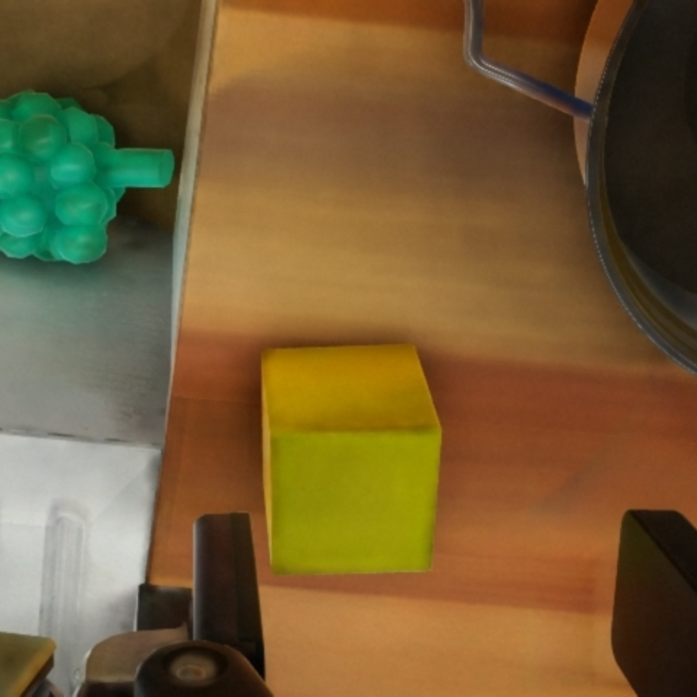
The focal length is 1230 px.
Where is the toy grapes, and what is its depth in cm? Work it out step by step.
Pixel: (0, 182)
Endpoints: (1, 250), (75, 101)
Size in pixels = sqrt((75 - 1)^2 + (250 - 101)^2) = 166 px
Physical size: about 4.0 cm
Depth = focal length * physical size / size in pixels = 1230 * 4.0 / 166 = 29.6 cm
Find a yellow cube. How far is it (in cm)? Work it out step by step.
Pixel: (363, 478)
Endpoints: (349, 345), (354, 573)
Size in pixels = sqrt((354 - 349)^2 + (573 - 345)^2) = 228 px
Physical size: about 4.1 cm
Depth = focal length * physical size / size in pixels = 1230 * 4.1 / 228 = 22.1 cm
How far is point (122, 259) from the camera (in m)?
0.310
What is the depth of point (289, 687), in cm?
27.5
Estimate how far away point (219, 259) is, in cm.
22.1
